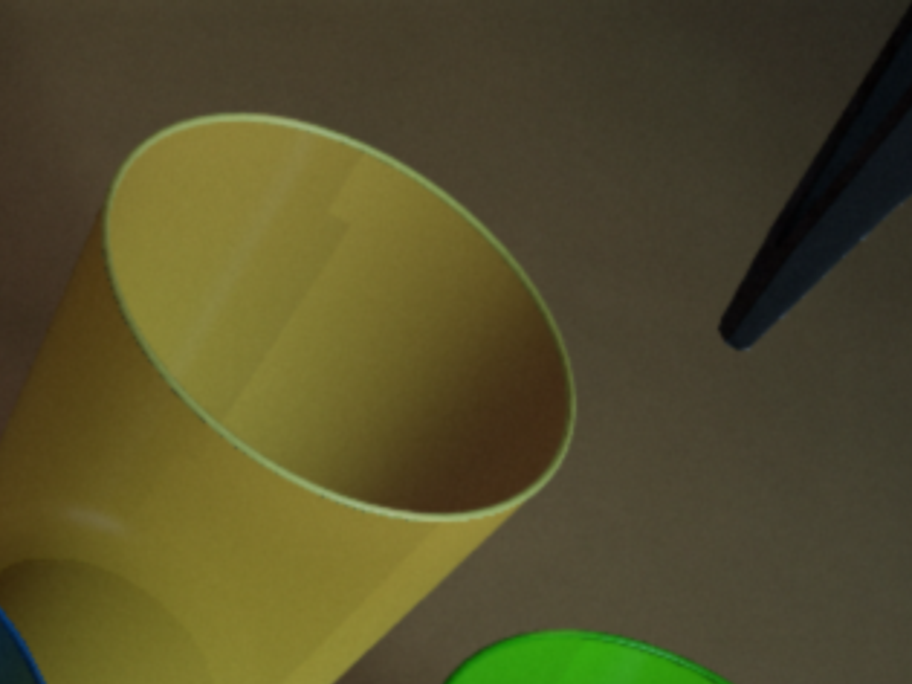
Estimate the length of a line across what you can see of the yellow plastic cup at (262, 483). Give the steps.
True size ~ 6.9 cm
Edges: (69, 278), (394, 622)
Size in pixels = sqrt((394 - 69)**2 + (622 - 278)**2) = 473 px
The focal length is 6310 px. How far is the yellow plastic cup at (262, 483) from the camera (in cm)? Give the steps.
Depth = focal length * true size / size in pixels = 6310 * 6.9 / 473 = 92.0 cm
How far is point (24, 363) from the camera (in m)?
1.010
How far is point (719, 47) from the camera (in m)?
1.150
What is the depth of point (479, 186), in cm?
109.2
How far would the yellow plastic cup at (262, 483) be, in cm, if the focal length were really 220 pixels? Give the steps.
Depth = focal length * true size / size in pixels = 220 * 6.9 / 473 = 3.2 cm
